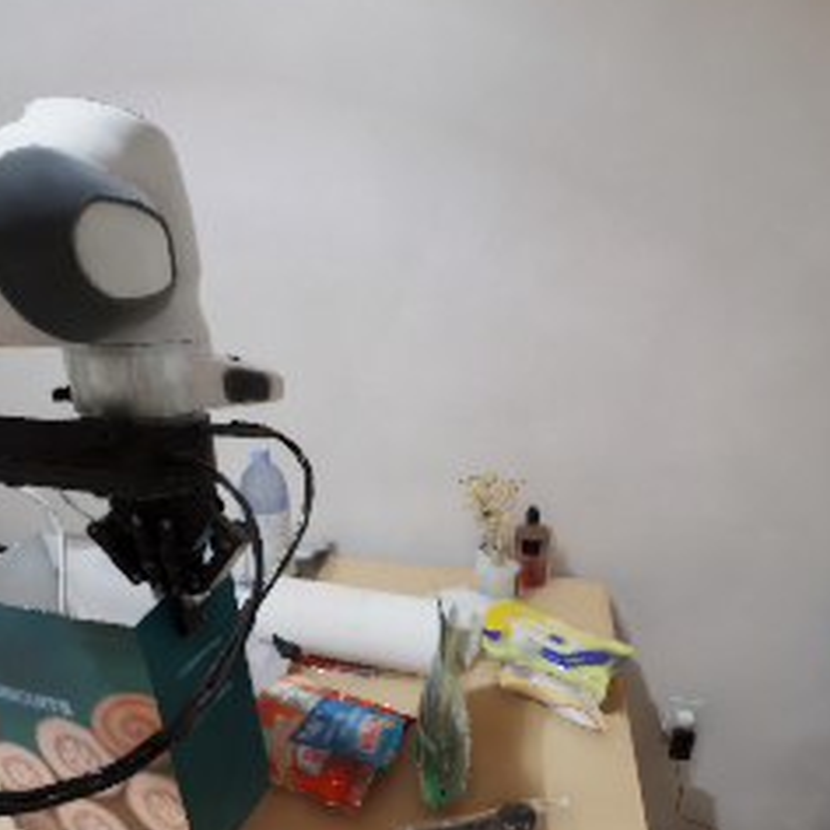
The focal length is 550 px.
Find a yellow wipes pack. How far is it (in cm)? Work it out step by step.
Position in the image: (583, 656)
Edges: (483, 622), (611, 675)
Size in pixels = √((611 − 483)² + (675 − 622)²) = 139 px
Real size ≈ 20.5 cm
Distance = focal length × real size ÷ size in pixels = 550 × 20.5 ÷ 139 = 81.1 cm
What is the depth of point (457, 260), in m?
0.930
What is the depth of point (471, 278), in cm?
93.5
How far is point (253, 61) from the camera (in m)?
0.882
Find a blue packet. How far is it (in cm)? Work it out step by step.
Position in the image: (379, 740)
Edges: (305, 717), (399, 742)
Size in pixels = √((399 − 305)² + (742 − 717)²) = 97 px
Real size ≈ 12.0 cm
Distance = focal length × real size ÷ size in pixels = 550 × 12.0 ÷ 97 = 68.0 cm
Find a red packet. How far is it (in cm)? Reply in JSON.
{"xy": [309, 775], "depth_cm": 60.2}
